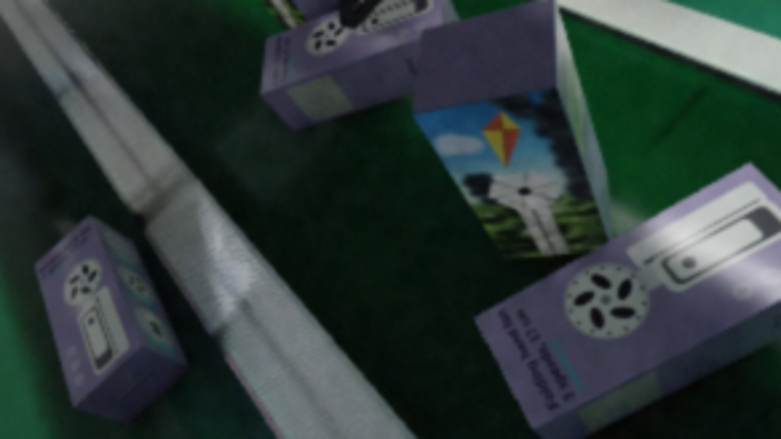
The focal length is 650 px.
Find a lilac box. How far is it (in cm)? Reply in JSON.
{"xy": [648, 317], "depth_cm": 37.5}
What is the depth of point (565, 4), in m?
0.595
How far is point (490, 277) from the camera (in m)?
0.506
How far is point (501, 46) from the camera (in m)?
0.358
